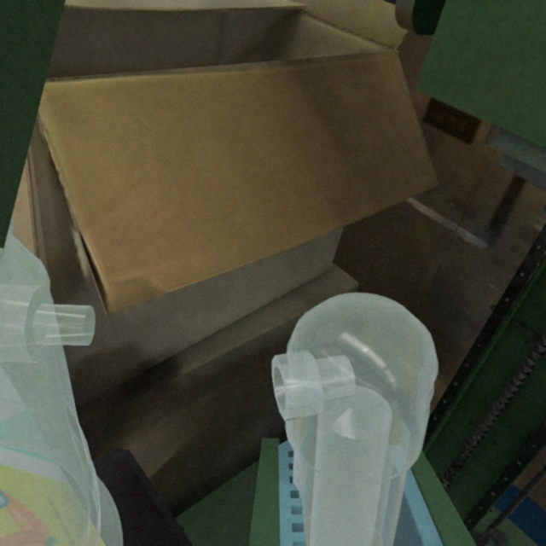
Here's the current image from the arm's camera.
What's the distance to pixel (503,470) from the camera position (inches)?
about 27.8 inches
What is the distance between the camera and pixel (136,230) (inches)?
about 16.5 inches
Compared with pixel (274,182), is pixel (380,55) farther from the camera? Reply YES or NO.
YES
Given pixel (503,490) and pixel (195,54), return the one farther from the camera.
pixel (195,54)
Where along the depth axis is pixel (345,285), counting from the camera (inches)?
about 35.1 inches
